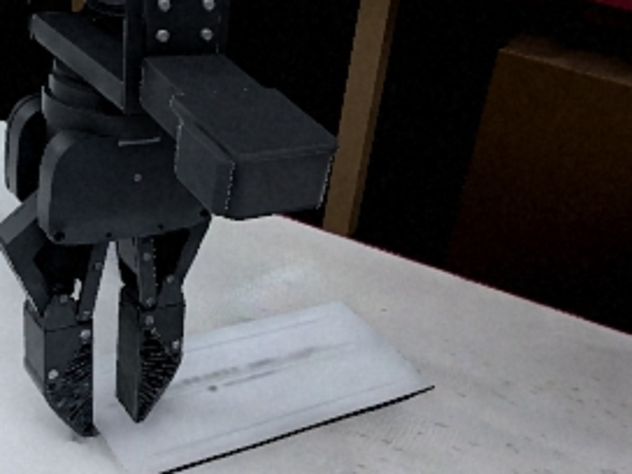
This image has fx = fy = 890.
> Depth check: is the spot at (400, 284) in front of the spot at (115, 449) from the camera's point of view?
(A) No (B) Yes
(A) No
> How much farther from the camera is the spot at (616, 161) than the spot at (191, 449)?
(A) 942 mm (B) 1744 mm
(B) 1744 mm
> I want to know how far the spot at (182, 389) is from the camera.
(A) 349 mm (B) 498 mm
(B) 498 mm
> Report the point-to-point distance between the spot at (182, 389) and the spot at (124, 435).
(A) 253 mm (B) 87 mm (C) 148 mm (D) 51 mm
(D) 51 mm
